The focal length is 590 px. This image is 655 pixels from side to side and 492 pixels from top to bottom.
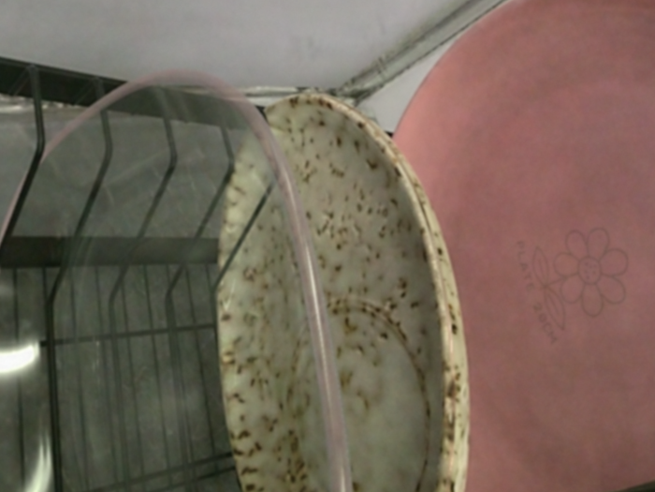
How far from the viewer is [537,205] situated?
0.746ft

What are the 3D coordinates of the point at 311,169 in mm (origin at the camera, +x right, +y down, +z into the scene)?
(-7, -31, 229)

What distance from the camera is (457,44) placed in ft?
0.754

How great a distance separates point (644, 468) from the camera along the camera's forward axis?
0.625 ft

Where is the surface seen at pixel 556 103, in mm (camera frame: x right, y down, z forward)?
(85, -54, 218)

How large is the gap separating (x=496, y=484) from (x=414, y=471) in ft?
0.251

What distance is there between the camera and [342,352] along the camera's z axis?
0.203m

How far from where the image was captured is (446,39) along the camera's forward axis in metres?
0.661

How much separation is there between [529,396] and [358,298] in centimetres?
8.1

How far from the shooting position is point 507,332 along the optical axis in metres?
0.241

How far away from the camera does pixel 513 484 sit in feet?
0.763

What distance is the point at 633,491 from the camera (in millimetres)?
40

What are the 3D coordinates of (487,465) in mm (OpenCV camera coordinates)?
(61, 82, 242)

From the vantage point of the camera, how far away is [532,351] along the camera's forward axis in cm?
23.0

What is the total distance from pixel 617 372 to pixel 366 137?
0.360 feet

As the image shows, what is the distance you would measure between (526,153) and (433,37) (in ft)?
1.513

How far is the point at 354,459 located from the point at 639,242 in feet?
0.369
